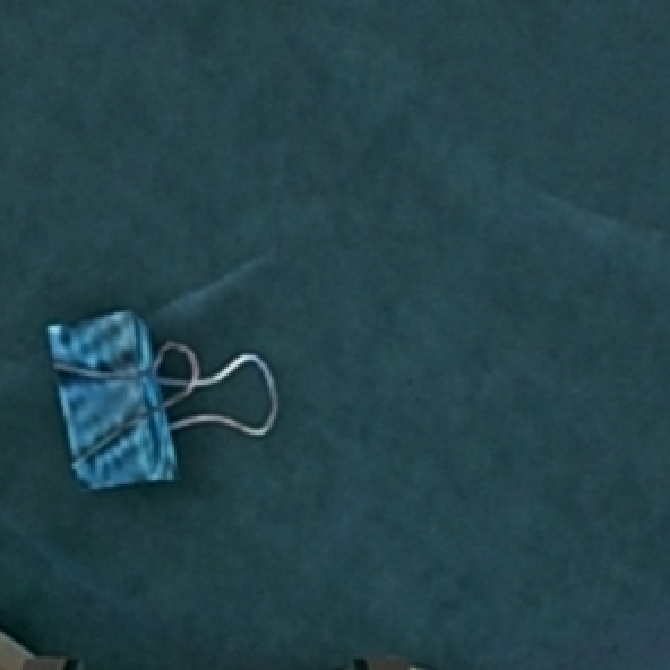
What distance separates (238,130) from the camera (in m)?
0.250

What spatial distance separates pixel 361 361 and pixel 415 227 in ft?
0.087

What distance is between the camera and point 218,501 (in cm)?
26.2

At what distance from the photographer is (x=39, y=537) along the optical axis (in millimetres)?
260

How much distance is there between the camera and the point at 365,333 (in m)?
0.258

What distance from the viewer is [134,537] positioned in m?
0.261

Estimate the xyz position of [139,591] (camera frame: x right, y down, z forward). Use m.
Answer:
(-0.038, 0.050, 0.263)

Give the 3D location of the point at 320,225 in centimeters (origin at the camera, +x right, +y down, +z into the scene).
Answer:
(-0.3, -2.0, 25.4)

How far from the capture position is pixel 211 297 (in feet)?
0.837

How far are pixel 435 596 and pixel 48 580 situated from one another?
76mm

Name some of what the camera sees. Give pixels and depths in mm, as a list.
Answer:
- blue binder clip (121, 397): 247 mm

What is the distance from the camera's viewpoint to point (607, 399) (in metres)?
0.264

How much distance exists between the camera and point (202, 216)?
25.2 centimetres

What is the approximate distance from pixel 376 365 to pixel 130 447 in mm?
49

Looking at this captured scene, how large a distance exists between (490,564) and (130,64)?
11.7cm
